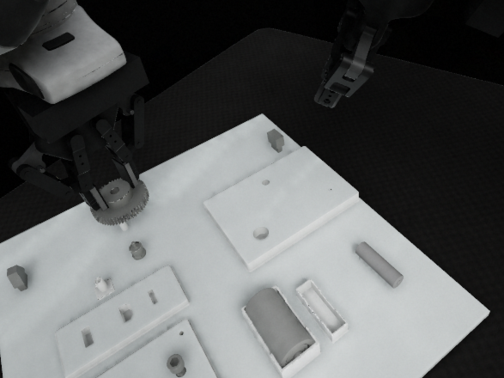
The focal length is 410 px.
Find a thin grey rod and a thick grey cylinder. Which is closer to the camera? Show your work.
Thin grey rod: pixel (386, 271), depth ≈ 38.7 cm
Thick grey cylinder: pixel (267, 316), depth ≈ 34.9 cm
Depths: 34.9 < 38.7
Closer to the camera: thick grey cylinder
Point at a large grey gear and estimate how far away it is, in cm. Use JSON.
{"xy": [117, 198], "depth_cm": 44.3}
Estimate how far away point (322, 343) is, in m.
0.358
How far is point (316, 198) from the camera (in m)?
0.467
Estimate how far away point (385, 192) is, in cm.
48.7
